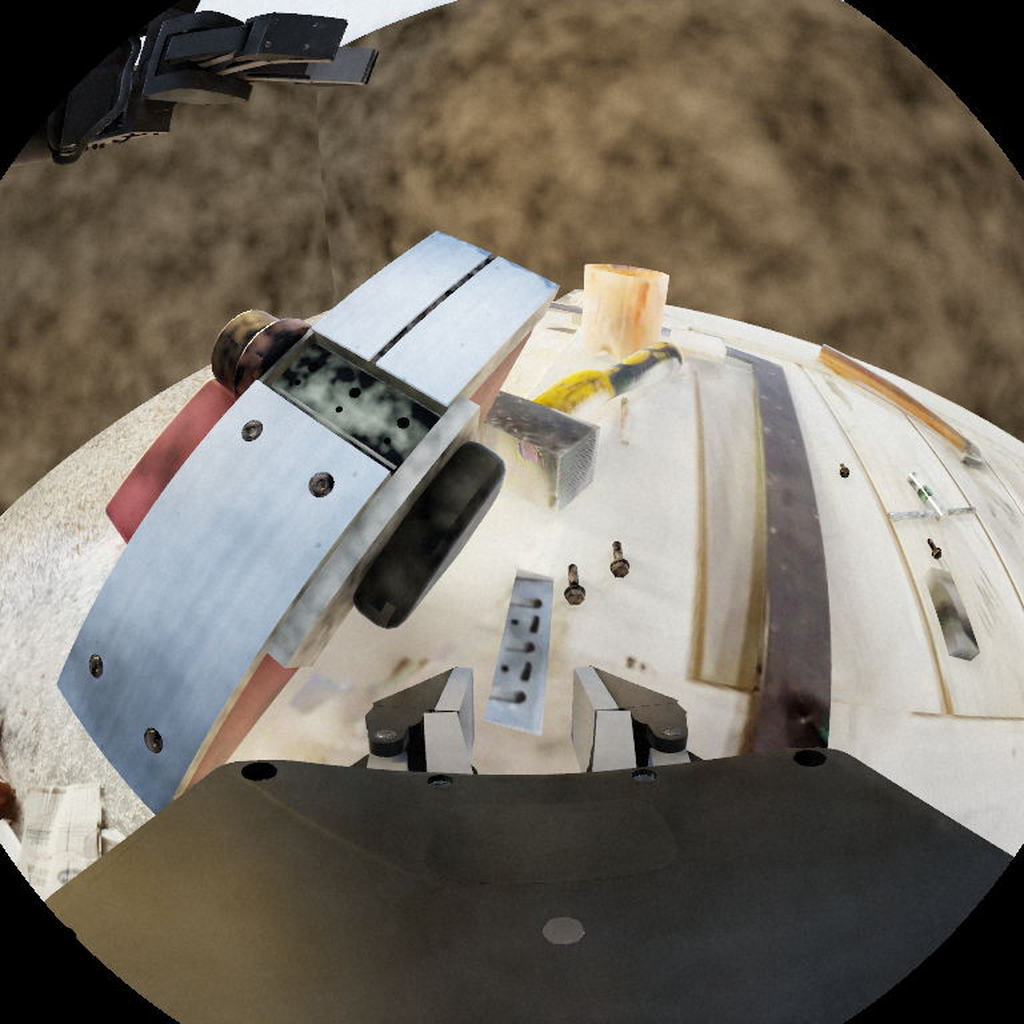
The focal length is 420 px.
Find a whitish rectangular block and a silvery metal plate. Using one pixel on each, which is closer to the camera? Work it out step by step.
Whitish rectangular block: pixel (710, 350), depth ≈ 45.8 cm
Silvery metal plate: pixel (523, 651), depth ≈ 18.0 cm
Compare the depths: 18.0 < 45.8
Closer to the camera: silvery metal plate
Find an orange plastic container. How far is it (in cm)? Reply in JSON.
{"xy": [632, 302], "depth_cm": 38.3}
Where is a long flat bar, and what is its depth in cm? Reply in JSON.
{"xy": [796, 651], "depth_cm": 17.2}
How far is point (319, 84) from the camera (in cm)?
15.1
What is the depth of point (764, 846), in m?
0.025
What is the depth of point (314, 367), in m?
0.148
